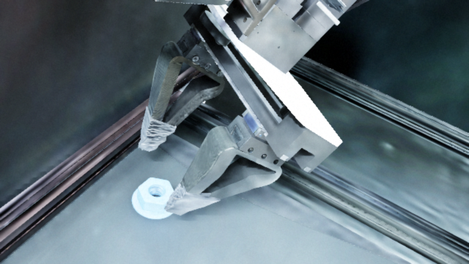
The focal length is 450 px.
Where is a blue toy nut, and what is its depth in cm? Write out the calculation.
Location: (150, 210)
Opposite edges: (151, 219), (153, 177)
Span in the image = sqrt((153 - 151)^2 + (219 - 177)^2) = 42 px
Real span: about 3.2 cm
Distance = focal length * real span / span in the image = 450 * 3.2 / 42 = 34.3 cm
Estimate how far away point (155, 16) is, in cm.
35.8
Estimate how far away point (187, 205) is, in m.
0.29
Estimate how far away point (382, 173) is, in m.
0.44
